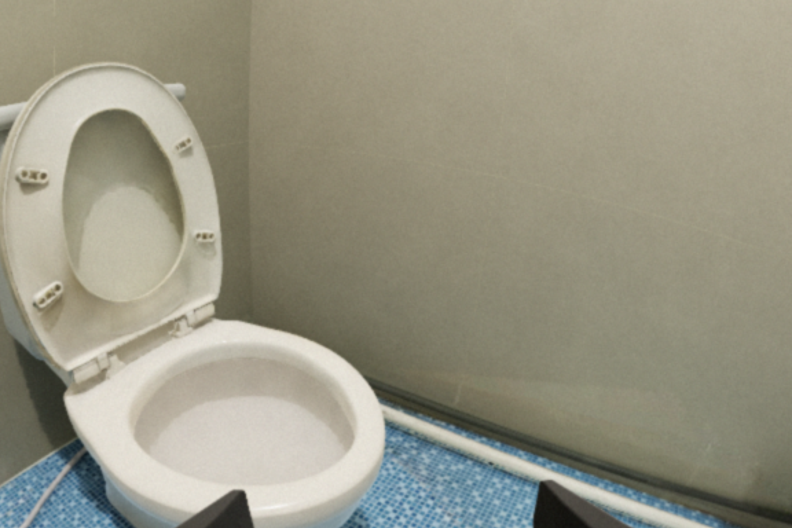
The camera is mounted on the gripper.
How do I reposition the tool tip sideways and up or down so it's aimed at pixel (x=327, y=516) (centimetres)?
5.7 centimetres left, then 30.1 centimetres down
Give me the range from the camera to pixel (x=327, y=516). Give it in centimetres.
Roughly 52.2 centimetres
